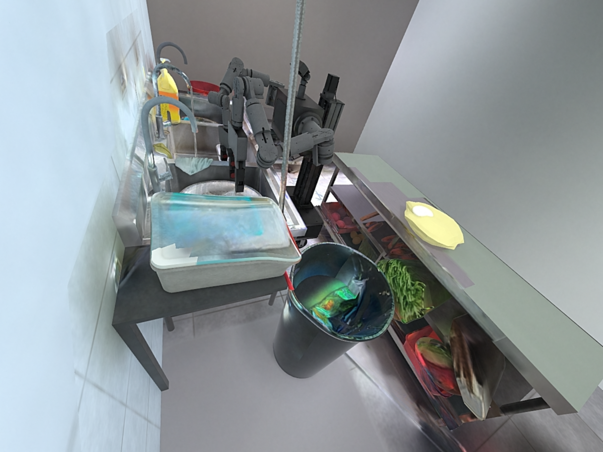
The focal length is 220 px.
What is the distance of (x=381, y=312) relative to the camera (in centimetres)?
95.6

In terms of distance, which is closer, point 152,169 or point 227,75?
point 152,169

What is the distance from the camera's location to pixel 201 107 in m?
2.025

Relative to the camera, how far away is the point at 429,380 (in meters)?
1.206

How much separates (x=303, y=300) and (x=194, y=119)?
0.915 metres

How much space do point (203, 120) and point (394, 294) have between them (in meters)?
2.153

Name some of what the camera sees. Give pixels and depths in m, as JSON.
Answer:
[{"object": "black bin", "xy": [354, 304], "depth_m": 1.108}, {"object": "pale green cloth", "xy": [190, 168], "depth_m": 1.218}, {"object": "plastic box", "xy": [255, 267], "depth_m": 0.709}, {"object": "grey tap", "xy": [159, 100], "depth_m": 0.763}]

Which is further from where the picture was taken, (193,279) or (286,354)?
(286,354)

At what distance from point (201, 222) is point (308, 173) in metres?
1.046

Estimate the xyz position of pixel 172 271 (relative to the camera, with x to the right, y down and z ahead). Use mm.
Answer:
(-344, 121, 582)

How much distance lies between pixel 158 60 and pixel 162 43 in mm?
109

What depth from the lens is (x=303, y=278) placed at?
115.6 centimetres

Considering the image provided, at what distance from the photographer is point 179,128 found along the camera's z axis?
5.185 feet

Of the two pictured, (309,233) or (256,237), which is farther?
(309,233)

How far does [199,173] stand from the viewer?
50.33 inches

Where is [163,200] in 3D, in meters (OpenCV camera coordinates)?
(-0.460, -0.086, 0.730)

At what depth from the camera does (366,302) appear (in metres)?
1.072

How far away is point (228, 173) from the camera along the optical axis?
1349mm
